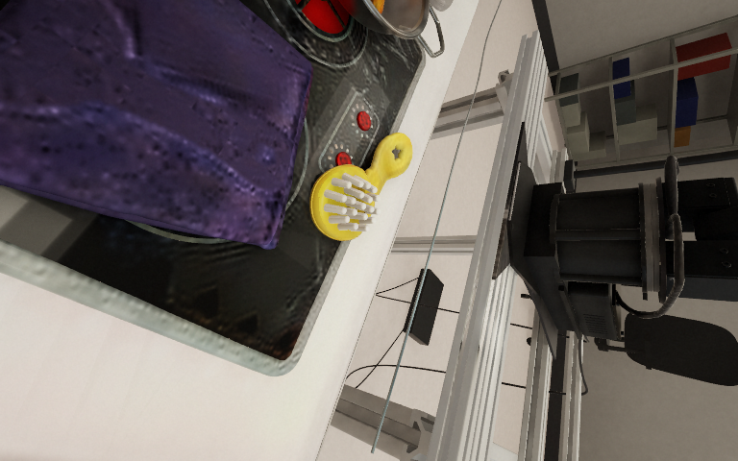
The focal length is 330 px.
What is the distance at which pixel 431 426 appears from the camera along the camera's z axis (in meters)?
0.272

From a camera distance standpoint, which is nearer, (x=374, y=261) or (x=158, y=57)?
(x=158, y=57)

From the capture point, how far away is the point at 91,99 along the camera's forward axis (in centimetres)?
10.1

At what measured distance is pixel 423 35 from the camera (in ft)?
0.952

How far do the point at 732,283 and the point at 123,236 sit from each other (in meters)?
0.356

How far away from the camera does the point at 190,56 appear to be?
4.87 inches

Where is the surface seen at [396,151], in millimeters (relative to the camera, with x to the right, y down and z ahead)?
(21, -61, 251)

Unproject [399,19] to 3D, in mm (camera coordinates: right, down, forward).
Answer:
(21, -146, 227)

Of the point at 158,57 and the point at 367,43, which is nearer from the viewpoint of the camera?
the point at 158,57

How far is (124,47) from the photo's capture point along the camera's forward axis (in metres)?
0.108

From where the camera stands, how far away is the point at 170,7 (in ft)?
0.390

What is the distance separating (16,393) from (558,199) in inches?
14.18

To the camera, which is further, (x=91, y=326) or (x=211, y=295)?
(x=211, y=295)

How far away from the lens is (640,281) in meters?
0.266

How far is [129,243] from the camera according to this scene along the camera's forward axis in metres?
0.115

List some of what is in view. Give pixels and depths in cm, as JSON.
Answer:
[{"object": "yellow dish brush", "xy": [345, 217], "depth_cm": 17.1}, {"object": "silver pan", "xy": [399, 12], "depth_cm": 22.9}]

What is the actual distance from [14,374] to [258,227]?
3.35 inches

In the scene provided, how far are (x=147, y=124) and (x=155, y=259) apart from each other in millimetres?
48
